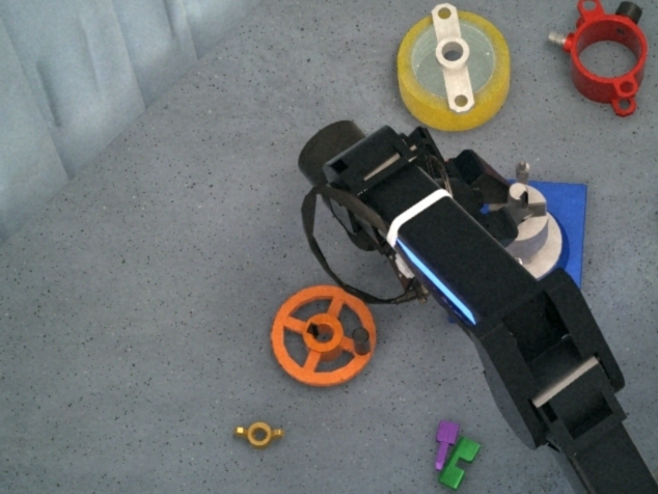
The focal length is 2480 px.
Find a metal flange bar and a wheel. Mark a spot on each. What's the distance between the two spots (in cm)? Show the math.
Metal flange bar: at (436, 39), depth ≈ 235.8 cm
Wheel: at (365, 346), depth ≈ 225.3 cm
Offset across the image ≈ 29.4 cm
Depth offset = 235.8 - 225.3 = 10.5 cm
Total distance = √(offset across the image² + depth offset²) = √(29.4² + 10.5²) = 31.2 cm
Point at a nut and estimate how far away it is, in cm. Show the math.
Position in the image: (261, 426)
Edges: (236, 435), (283, 435)
Span in the image = 283 - 236 = 47 px
Real span ≈ 4.4 cm
Depth = focal length · real span / span in the image = 2480 · 4.4 / 47 = 232.2 cm
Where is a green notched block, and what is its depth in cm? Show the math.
Position in the image: (446, 478)
Edges: (446, 486), (471, 440)
Span in the image = √((471 - 446)² + (486 - 440)²) = 52 px
Real span ≈ 4.8 cm
Depth = focal length · real span / span in the image = 2480 · 4.8 / 52 = 228.9 cm
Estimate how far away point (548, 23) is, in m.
2.42
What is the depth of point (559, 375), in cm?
185.5
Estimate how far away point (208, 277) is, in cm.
233.9
